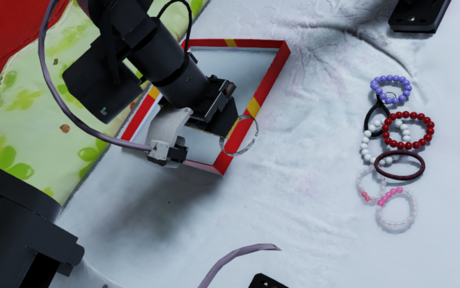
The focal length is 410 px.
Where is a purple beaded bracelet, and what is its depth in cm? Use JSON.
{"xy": [387, 101], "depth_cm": 57.0}
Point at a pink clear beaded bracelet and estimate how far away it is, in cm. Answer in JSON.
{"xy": [409, 195], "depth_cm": 49.1}
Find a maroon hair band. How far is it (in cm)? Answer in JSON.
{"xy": [417, 173], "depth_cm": 50.0}
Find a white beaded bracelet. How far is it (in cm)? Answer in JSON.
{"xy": [372, 159], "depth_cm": 53.7}
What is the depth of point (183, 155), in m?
0.51
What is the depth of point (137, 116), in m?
0.84
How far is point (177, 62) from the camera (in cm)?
47.0
